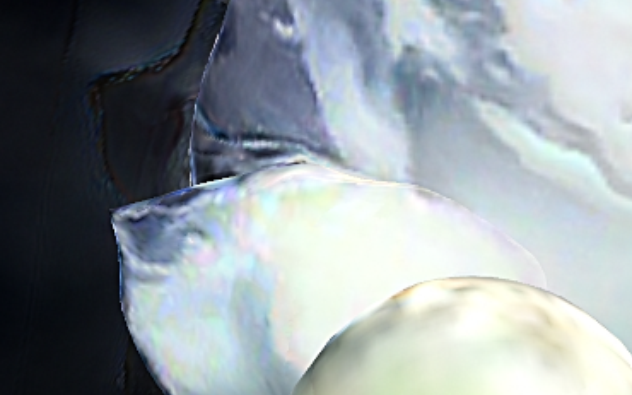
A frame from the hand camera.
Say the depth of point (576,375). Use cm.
about 9.1 cm

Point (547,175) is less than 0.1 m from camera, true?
no

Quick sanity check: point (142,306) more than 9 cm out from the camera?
yes

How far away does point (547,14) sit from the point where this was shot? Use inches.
about 7.5 in

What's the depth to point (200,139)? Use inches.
about 9.7 in

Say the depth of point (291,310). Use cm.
about 19.6 cm

